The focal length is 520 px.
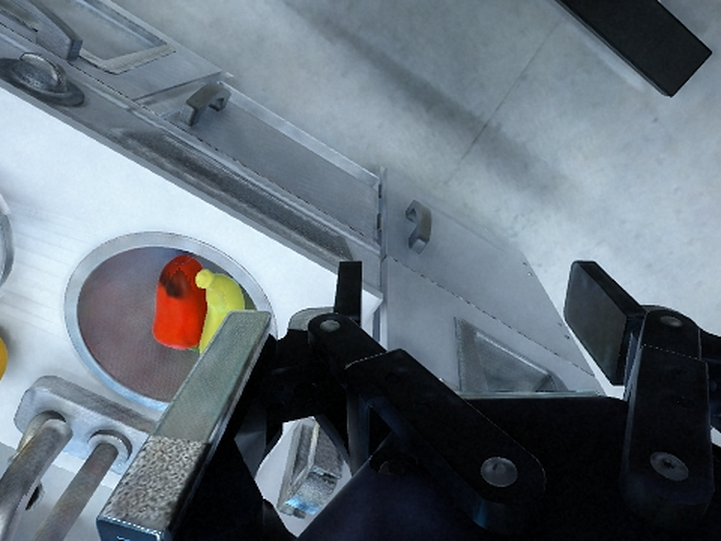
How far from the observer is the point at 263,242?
37.6cm

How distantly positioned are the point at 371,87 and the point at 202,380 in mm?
713

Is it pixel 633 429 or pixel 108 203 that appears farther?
pixel 108 203

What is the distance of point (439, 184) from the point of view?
808mm

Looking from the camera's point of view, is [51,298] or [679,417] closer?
[679,417]

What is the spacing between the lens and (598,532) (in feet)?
0.243

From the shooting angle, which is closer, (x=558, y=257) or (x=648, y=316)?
(x=648, y=316)

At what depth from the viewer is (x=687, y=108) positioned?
2.439 feet

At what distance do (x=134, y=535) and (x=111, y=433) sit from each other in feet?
1.352

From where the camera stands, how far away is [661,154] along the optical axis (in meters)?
0.773

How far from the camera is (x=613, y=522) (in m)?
0.075

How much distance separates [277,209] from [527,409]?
347 millimetres

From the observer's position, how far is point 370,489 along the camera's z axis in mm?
83

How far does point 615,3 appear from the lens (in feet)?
2.096

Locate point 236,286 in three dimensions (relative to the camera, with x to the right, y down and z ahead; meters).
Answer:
(-0.100, 0.013, 0.427)

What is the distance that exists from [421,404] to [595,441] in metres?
0.031

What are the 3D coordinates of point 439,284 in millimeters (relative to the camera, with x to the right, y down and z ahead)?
(74, 13, 486)
